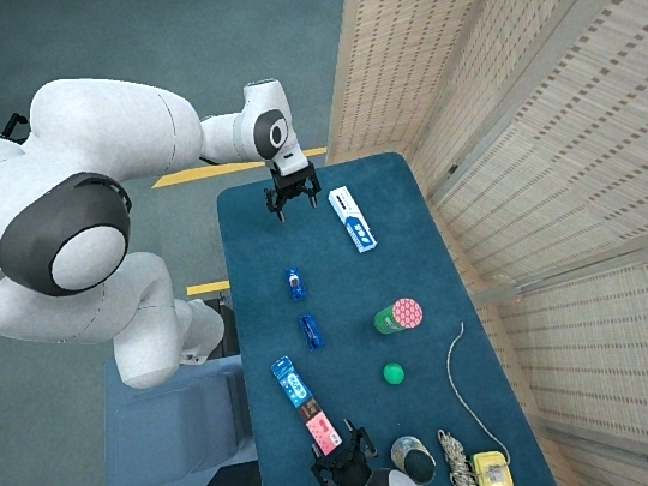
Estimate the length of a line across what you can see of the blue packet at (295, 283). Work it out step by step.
Physical size: about 9.4 cm
Edges: (290, 269), (300, 298)
Apparent size = sqrt((300 - 290)^2 + (298 - 269)^2) = 31 px
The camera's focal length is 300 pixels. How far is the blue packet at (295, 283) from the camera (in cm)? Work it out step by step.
Depth = focal length * physical size / apparent size = 300 * 9.4 / 31 = 91.0 cm
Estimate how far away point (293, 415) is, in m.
0.81
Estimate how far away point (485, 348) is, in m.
0.85
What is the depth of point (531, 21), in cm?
65.1
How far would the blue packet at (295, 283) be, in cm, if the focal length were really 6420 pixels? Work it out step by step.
Depth = focal length * physical size / apparent size = 6420 * 9.4 / 31 = 1946.7 cm
